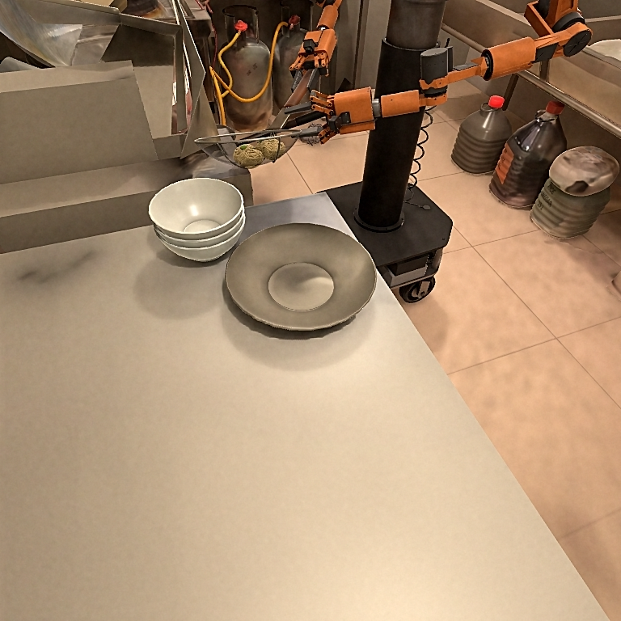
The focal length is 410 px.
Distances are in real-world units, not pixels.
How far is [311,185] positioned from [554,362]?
1.516 m

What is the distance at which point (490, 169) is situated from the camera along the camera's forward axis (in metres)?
2.475

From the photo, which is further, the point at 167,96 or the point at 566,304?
the point at 566,304

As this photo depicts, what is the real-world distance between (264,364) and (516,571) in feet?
1.388

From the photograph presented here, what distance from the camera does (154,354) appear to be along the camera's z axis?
2.196 feet

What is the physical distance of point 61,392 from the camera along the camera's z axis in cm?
62.1

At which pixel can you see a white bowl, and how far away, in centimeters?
(189, 215), 82.0 centimeters

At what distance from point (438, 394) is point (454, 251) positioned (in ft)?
5.081

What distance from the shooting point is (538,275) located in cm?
194.3

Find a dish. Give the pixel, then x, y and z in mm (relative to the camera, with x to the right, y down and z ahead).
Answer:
[292, 267], at (-35, -83, 799)

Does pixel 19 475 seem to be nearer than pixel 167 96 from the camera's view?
Yes

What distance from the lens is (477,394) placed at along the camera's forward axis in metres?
1.526

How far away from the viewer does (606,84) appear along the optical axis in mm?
1621

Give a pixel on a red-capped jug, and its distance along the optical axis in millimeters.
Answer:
(481, 134), 2313 millimeters

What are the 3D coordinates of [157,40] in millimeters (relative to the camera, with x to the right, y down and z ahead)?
(-397, -698, 1073)

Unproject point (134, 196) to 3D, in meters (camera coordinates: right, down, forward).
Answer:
(-0.397, -0.259, 0.937)

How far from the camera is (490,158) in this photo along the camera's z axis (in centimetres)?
241.3

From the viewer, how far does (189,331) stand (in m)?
0.702

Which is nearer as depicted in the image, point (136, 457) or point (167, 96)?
point (136, 457)

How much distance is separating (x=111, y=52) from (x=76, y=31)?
0.816 metres
